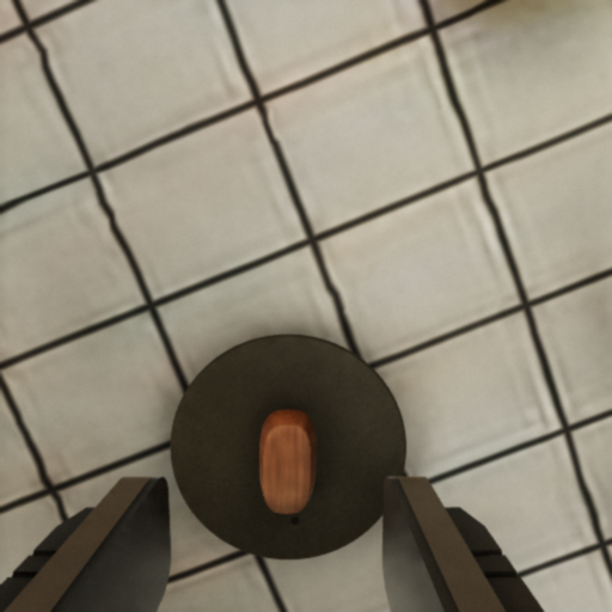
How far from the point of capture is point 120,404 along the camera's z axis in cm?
11.5

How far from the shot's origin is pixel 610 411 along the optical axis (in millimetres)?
116

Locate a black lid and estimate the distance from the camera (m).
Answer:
[271, 467], 0.095 m

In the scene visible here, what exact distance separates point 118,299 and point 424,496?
9.0 cm

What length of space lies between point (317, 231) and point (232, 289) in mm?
28

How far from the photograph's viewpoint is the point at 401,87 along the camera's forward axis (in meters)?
0.106

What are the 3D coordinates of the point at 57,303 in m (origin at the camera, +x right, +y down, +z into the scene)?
(-0.068, -0.001, 0.112)

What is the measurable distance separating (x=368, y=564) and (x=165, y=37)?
0.508ft

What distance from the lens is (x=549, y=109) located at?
0.107m

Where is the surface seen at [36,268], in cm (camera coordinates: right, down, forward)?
(-7.3, -1.0, 11.1)

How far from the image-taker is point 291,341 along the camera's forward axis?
0.101 m

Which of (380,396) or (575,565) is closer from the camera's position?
(380,396)

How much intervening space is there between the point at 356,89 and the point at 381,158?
1.9cm

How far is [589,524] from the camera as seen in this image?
0.121 meters

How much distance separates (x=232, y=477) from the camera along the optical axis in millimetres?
104

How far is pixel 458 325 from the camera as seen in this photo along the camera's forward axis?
112mm
